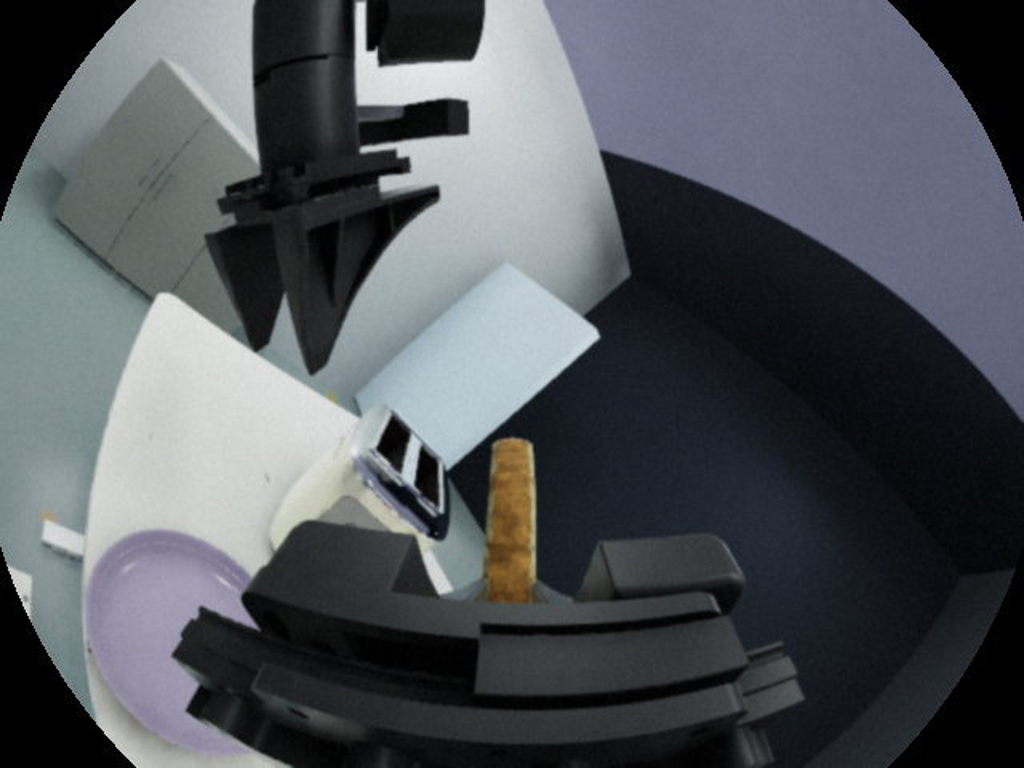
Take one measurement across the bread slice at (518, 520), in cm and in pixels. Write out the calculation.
Real size: about 2.0 cm
Edge pixels: (486, 520), (536, 520)
Size in the image = 536 - 486 = 50 px
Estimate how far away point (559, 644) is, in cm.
3.2
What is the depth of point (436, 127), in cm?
19.0
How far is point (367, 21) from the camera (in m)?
0.108
